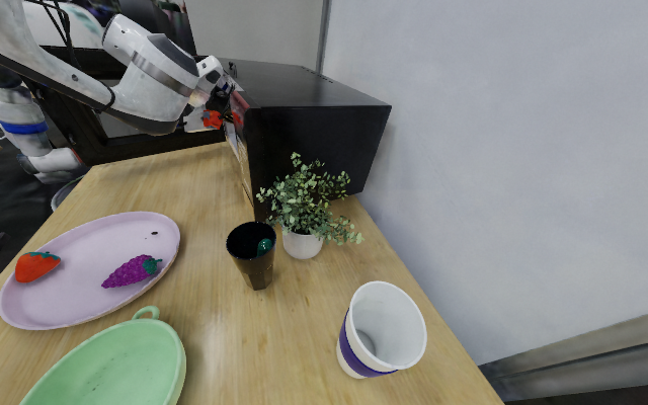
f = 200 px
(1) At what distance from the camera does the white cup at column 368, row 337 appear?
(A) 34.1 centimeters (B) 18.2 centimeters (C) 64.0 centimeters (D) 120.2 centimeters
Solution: A
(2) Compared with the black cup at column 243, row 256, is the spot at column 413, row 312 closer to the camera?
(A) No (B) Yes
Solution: B
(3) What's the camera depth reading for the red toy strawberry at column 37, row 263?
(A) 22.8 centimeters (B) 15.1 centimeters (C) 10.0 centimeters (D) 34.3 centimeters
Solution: D
